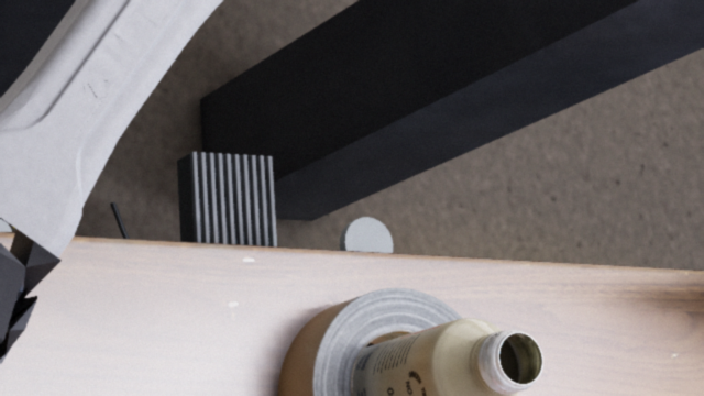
Q: Please report the distance between the lens and pixel (644, 22). Report lengths in metres.
A: 1.59 metres
Q: Is pixel (403, 87) more distant from the camera than 0.8 metres?
A: yes
Q: What's the range from the camera to pixel (521, 274) in metres?
A: 1.36 metres
Q: Please tell me the depth of pixel (688, 232) as seen from the camera. Report lengths in metres.
A: 2.58 metres
Q: For this image, determine the depth of pixel (279, 123). Report lengths in metres.
A: 2.07 metres
